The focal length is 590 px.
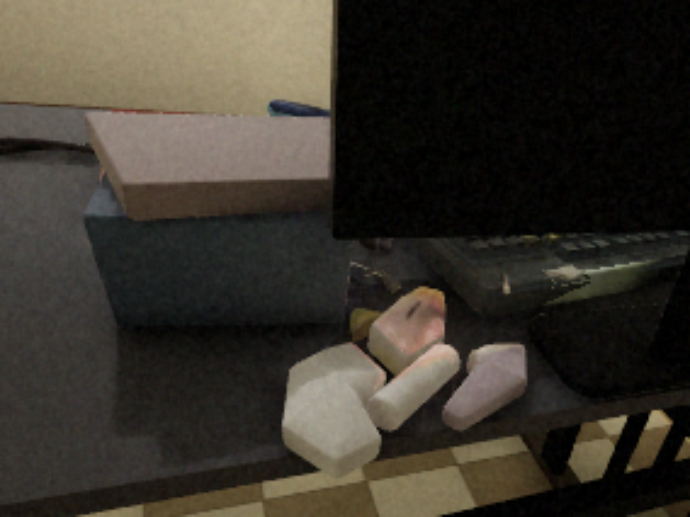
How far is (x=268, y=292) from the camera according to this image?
1.409 feet

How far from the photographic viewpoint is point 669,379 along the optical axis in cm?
38.9

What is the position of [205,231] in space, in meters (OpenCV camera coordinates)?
(-0.076, -0.011, 0.392)

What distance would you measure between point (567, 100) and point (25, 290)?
0.388 meters

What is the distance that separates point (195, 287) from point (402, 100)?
199mm

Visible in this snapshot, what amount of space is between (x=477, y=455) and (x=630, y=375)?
1.009m

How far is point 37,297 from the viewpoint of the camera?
0.472m

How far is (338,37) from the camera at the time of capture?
281mm

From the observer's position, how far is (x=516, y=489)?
122.3cm

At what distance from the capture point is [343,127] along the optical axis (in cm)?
29.7

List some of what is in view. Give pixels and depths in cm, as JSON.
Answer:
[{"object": "white angular block", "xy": [343, 423], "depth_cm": 32.9}, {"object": "flat pinkish-grey box", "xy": [205, 178], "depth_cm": 38.5}]

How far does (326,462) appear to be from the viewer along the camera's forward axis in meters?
0.317

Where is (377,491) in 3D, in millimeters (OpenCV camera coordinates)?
(75, 504, 1226)

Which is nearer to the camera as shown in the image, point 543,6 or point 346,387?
point 543,6

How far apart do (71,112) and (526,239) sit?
0.581 metres

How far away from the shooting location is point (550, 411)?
371mm
